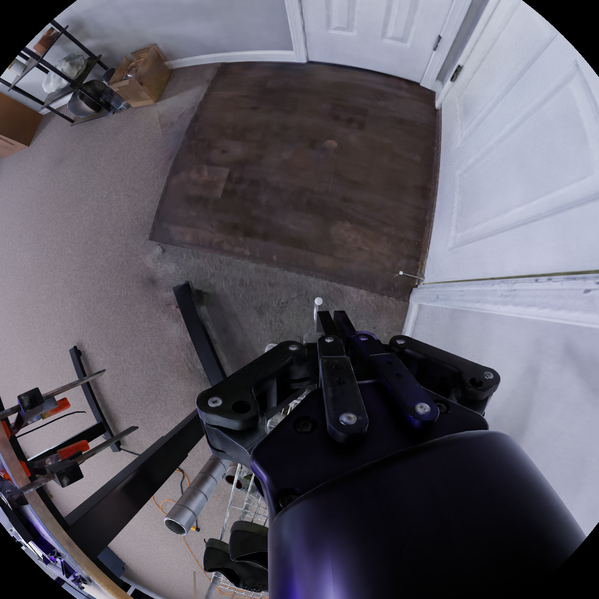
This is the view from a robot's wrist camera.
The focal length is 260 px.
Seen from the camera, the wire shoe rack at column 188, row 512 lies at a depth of fourteen centimetres.
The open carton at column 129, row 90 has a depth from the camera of ninety centimetres.
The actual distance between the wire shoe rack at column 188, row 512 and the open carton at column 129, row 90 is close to one hundred eighty centimetres.
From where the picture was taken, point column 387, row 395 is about nine centimetres away.
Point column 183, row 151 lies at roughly one hundred five centimetres from the camera.
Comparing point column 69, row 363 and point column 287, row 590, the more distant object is point column 69, row 363.
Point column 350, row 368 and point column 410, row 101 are one hundred forty-one centimetres apart.
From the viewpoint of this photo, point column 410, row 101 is ninety-two centimetres away.
